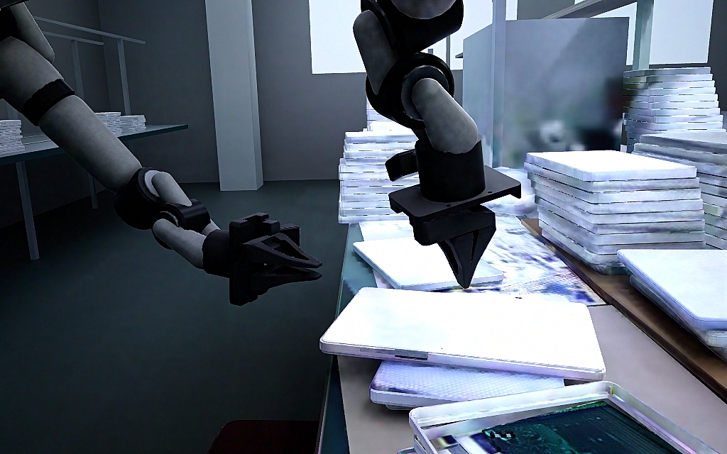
Which sits further from the lens, the brown board at pixel (669, 338) or the pale rectangular slab at pixel (589, 255)?
Answer: pale rectangular slab
Ranking the spot at pixel (583, 402) and the spot at pixel (183, 378) by distance from the camera, which comes out farther?
Answer: spot at pixel (183, 378)
Which has more distance from the camera: the spot at pixel (361, 228) or the spot at pixel (531, 43)?
Answer: spot at pixel (531, 43)
Between the spot at pixel (59, 91) and the spot at pixel (586, 103), which is further from where the shot was taken?
Answer: spot at pixel (586, 103)
What's the distance to the spot at pixel (23, 431) from the camera position? Report lengths in millimeters.
Answer: 1855
Estimate the true distance between the brown board at pixel (669, 338) and the pale rectangular slab at pixel (589, 255). Report lengths in millimeters.
Answer: 227
